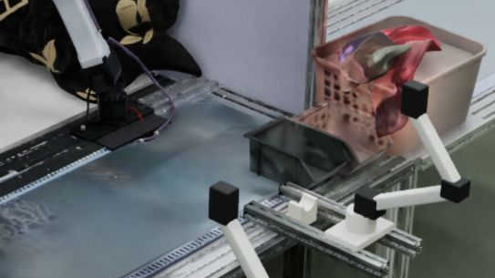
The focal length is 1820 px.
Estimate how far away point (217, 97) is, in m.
4.02
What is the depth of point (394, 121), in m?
3.66
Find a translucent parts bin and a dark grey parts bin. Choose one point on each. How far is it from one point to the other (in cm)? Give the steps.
Translucent parts bin: at (360, 137), depth ≈ 380.9 cm
Dark grey parts bin: at (283, 139), depth ≈ 378.0 cm
Difference in the image plane ≈ 16.0 cm
Depth difference = 380.9 − 378.0 = 2.9 cm
Distance = √(difference in the image plane² + depth difference²) = √(16.0² + 2.9²) = 16.3 cm
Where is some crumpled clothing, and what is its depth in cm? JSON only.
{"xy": [355, 65], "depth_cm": 374.3}
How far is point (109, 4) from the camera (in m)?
3.99
